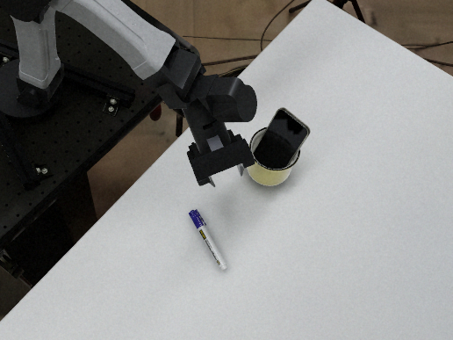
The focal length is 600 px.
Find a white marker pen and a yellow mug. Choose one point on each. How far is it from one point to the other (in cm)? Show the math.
White marker pen: pixel (201, 230), depth ~ 114.4 cm
Yellow mug: pixel (279, 176), depth ~ 115.6 cm
Gap in the image plane ~ 18.3 cm
Depth gap = 115.6 - 114.4 = 1.2 cm
Distance = sqrt(gap in the image plane**2 + depth gap**2) = sqrt(18.3**2 + 1.2**2) = 18.3 cm
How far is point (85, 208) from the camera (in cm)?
148.9
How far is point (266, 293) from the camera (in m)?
1.108
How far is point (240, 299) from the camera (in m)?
1.103
